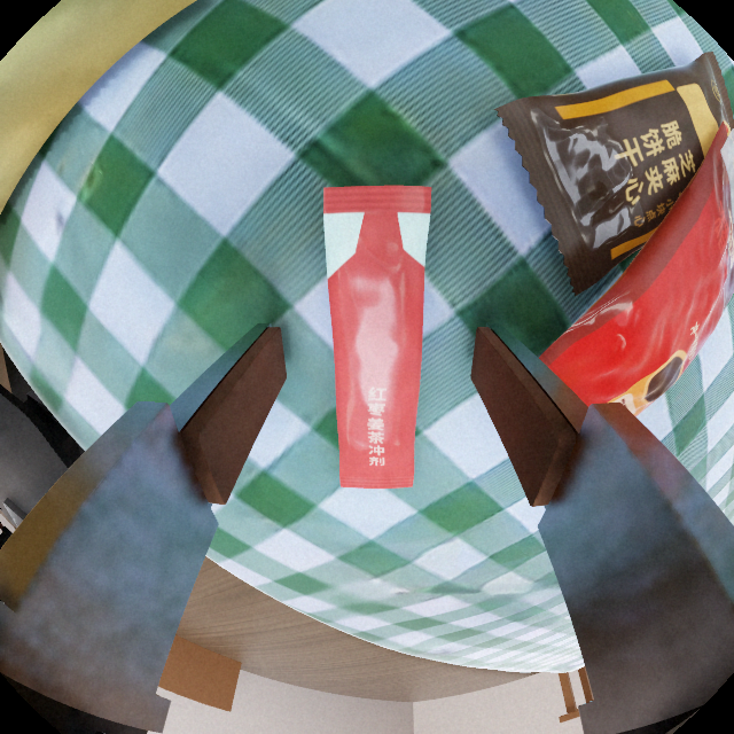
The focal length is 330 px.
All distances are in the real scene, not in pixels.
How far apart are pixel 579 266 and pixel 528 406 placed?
4.9cm

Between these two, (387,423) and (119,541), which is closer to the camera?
(119,541)

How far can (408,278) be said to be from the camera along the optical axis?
0.077 m

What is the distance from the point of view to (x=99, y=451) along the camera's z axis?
0.028 metres

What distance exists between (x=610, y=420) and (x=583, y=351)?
4.4 cm

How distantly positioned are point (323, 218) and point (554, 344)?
0.062 m

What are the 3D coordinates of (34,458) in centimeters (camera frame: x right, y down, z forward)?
(-37.6, 10.3, 22.6)

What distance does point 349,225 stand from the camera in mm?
73

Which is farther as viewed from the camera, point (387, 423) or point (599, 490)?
point (387, 423)

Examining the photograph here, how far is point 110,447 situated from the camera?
0.029m

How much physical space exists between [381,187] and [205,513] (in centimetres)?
7.6

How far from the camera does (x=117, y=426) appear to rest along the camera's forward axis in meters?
0.033

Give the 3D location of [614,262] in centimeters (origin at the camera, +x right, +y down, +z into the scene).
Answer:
(6.8, -2.9, 7.0)

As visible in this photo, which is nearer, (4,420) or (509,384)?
(509,384)

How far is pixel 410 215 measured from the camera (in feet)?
0.237

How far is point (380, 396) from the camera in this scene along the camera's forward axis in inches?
3.59

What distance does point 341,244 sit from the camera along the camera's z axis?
0.244 feet

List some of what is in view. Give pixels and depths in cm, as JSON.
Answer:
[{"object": "red stick sachet", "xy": [387, 272], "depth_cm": 7.6}]
